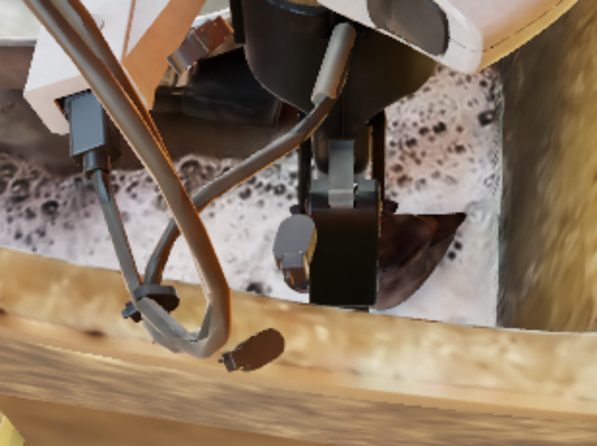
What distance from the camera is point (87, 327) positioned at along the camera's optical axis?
350 millimetres

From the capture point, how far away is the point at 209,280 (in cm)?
22.4

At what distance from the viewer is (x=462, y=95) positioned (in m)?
0.58

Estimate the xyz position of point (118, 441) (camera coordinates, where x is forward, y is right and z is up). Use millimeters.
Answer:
(765, -128, -155)

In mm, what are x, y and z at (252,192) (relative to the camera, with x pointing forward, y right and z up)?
(554, -24, 16)

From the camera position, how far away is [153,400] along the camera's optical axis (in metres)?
0.47

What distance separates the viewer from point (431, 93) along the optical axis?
1.902ft

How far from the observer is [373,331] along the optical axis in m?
0.35

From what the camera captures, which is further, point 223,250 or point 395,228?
point 223,250

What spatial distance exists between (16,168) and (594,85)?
0.30 meters

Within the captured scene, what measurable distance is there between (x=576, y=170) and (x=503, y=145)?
0.316 ft

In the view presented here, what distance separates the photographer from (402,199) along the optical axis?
21.53 inches

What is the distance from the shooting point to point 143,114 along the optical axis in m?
0.21

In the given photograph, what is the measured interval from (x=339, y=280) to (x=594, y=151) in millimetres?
117

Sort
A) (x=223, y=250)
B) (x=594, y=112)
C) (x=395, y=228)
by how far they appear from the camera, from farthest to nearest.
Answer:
(x=223, y=250), (x=395, y=228), (x=594, y=112)

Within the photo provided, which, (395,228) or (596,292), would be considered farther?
(395,228)

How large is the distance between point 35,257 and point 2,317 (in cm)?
2.3

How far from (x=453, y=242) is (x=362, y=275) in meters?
0.13

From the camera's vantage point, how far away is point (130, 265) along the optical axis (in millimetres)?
306

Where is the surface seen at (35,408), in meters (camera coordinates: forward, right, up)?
(0.726, -0.178, -0.125)

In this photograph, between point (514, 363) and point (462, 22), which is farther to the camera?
point (514, 363)

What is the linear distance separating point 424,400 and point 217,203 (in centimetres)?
22.8

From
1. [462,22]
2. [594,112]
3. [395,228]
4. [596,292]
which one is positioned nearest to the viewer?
[462,22]
